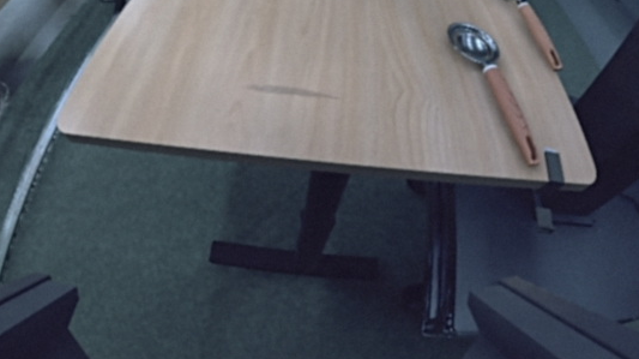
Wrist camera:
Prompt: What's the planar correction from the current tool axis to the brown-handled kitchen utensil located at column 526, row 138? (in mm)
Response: 243 mm to the right and 48 mm up

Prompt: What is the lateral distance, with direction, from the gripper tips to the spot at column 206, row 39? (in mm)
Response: 87 mm to the left

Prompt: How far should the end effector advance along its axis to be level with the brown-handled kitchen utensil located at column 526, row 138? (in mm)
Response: 219 mm

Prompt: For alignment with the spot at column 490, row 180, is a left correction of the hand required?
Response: no

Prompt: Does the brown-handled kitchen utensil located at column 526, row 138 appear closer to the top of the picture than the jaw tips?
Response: yes

